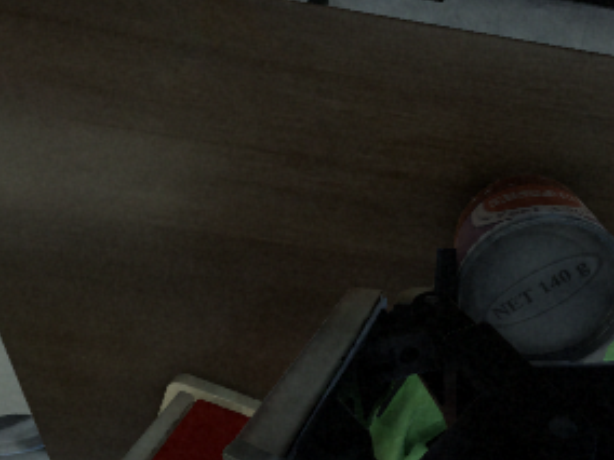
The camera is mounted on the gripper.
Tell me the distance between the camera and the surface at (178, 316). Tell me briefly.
267 mm or so.
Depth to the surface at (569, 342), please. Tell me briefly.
Depth: 134 mm.
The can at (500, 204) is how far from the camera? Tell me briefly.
It's 142 mm away.
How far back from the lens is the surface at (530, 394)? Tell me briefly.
That's 66 mm.
